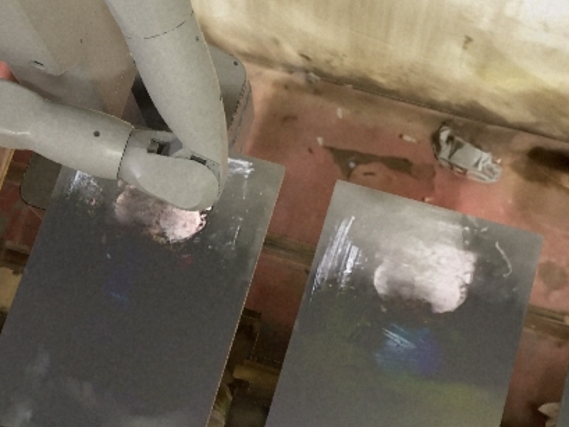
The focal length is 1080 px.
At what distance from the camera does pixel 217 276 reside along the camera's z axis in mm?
2016

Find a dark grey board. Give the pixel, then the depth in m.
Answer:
(372, 370), 1.964 m

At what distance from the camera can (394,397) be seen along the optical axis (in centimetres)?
195.0

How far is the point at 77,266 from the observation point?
2.02 meters

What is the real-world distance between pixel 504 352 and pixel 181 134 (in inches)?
28.60

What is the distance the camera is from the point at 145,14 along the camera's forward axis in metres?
1.58

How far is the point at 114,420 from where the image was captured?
1951 millimetres

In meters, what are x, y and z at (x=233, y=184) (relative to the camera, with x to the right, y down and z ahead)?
(-0.099, -0.056, 2.061)

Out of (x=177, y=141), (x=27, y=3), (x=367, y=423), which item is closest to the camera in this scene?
(x=27, y=3)

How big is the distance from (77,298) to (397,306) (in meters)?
0.59

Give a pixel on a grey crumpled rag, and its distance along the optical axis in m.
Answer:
[468,153], 3.003 m

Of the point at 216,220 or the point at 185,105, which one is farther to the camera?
the point at 216,220

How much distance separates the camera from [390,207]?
2.04 m

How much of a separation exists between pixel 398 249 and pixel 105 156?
23.34 inches

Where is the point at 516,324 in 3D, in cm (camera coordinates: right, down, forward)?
(42.8, 20.5, 197.8)

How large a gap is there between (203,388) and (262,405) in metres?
0.30

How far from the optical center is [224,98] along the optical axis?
2707mm

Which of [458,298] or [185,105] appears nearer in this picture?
[185,105]

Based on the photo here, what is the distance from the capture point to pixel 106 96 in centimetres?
213.1
